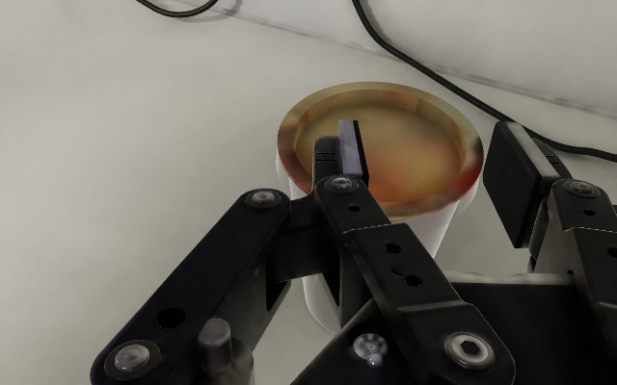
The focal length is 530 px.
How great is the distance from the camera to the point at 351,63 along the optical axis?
0.555 metres

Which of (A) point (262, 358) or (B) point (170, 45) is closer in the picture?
(A) point (262, 358)

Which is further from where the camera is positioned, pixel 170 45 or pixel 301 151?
pixel 170 45

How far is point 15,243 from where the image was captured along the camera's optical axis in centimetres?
38.2

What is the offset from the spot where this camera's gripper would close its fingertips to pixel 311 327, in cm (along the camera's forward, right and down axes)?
(17.0, -3.3, 10.1)

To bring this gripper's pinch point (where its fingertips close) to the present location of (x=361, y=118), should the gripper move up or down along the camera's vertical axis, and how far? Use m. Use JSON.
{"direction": "up", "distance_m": 0.025}

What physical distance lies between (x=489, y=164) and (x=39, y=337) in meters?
0.298

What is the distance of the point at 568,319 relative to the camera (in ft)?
0.288

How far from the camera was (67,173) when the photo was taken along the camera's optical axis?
17.06 inches

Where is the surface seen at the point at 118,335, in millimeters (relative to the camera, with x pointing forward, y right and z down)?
(82, -30, 22)

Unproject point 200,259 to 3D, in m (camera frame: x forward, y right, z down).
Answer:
(0.098, -0.020, 0.013)

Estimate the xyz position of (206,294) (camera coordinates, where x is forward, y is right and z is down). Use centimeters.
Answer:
(9.0, -1.7, 1.7)

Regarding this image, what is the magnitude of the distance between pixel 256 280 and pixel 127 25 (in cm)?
57.9

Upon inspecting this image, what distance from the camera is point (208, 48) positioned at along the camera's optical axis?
572mm

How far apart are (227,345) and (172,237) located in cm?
31.6

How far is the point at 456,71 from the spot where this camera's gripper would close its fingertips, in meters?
0.405

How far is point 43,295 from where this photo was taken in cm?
35.1

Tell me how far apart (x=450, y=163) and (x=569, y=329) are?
18.0 centimetres

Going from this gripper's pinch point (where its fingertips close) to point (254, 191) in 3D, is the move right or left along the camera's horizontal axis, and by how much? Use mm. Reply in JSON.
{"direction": "left", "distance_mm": 47}

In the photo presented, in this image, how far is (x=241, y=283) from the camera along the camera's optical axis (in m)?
0.096

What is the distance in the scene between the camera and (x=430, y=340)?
7.2 centimetres

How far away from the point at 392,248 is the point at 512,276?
0.024 meters

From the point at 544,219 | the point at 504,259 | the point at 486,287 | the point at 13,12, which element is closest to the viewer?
the point at 486,287

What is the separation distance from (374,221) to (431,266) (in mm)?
21

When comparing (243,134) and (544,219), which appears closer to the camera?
(544,219)

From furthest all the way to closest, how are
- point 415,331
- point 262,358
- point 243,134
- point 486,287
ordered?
point 243,134, point 262,358, point 486,287, point 415,331

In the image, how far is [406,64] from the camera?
55.3 centimetres
